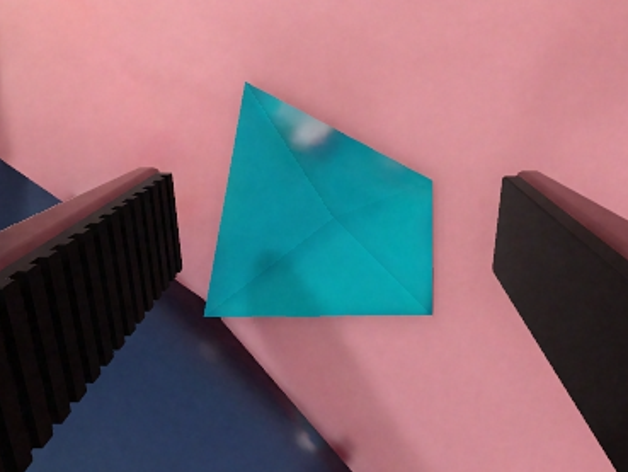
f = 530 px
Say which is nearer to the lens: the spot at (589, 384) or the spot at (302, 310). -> spot at (589, 384)
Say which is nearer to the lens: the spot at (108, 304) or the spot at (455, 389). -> spot at (108, 304)
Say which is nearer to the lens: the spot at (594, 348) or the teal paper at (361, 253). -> spot at (594, 348)
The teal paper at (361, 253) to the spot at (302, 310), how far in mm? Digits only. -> 22
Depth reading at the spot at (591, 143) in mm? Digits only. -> 138
